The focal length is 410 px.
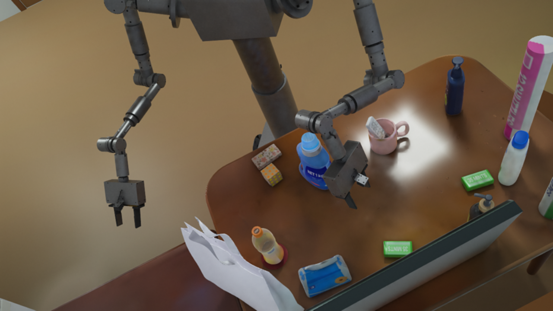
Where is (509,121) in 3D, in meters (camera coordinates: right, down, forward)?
(0.760, -0.111, 1.341)

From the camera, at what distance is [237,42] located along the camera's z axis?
1.514m

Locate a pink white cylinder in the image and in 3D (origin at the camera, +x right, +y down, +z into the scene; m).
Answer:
[525, 93], at (0.731, -0.183, 1.204)

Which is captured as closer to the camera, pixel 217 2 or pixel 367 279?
pixel 367 279

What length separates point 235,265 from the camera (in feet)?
3.425

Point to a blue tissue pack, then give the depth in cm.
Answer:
(328, 273), 122.7 cm

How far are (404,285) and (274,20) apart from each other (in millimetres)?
924

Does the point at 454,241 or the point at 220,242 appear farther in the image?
the point at 220,242

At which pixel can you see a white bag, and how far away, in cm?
(261, 295), 107.7 cm

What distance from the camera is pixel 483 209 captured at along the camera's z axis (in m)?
1.115

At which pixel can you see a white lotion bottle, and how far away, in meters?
(510, 165), 1.222 meters

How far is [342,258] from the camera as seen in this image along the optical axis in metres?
1.272

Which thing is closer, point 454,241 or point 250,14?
point 454,241

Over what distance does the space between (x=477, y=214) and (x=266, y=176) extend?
0.707 meters

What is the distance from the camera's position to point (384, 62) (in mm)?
1296

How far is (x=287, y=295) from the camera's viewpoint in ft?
3.675

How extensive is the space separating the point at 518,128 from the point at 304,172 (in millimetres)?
709

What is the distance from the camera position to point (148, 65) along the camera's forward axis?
1.670 metres

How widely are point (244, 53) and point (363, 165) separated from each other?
0.649 meters

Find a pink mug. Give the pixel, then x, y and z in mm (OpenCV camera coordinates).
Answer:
(391, 128), at (416, -96, 1488)

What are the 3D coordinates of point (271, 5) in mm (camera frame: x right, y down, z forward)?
(-16, -496, 1359)

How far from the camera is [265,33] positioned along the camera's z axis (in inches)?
55.65
